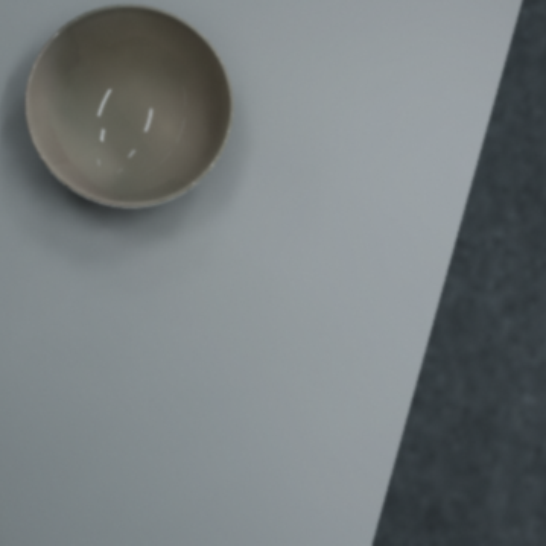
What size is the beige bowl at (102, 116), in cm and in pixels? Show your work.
Real span ≈ 15.1 cm
Edge pixels: (36, 59), (221, 152)
Span in the image = √((221 - 36)² + (152 - 59)²) = 207 px
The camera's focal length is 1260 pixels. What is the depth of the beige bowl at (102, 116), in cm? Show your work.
Depth = focal length · real span / span in the image = 1260 · 15.1 / 207 = 91.9 cm
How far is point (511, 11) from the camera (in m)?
1.034
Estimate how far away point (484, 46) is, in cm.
102.7
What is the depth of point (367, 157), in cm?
100.2
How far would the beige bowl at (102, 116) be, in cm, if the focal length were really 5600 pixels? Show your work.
Depth = focal length · real span / span in the image = 5600 · 15.1 / 207 = 408.5 cm
